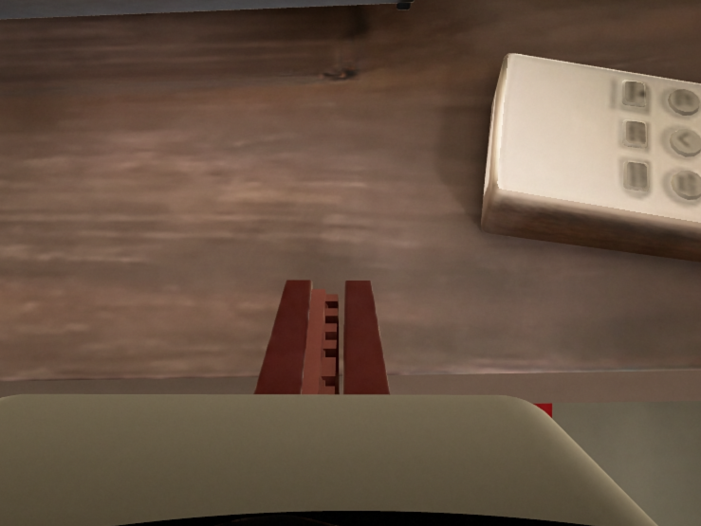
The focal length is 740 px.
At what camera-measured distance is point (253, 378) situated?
20.3 centimetres

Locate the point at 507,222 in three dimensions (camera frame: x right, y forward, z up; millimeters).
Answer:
(45, 212, 12)

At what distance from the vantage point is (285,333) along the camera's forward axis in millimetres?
97

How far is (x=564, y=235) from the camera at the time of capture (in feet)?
0.701

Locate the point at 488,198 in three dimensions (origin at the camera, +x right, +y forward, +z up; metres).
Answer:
(0.039, 0.209, 0.018)

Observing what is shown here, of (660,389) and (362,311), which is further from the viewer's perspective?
(660,389)

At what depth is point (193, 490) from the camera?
0.060 feet

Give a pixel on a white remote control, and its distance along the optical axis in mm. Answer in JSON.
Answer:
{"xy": [638, 137], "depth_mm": 209}

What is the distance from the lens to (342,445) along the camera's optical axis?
0.022 m

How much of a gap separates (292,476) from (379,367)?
7.1 centimetres

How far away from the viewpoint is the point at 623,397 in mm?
224

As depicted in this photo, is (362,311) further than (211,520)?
Yes

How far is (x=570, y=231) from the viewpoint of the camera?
0.211 meters

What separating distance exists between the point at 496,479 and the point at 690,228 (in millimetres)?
202

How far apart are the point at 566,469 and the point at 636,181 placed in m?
0.199

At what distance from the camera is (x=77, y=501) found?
18 millimetres

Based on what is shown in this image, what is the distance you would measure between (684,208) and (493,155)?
54mm
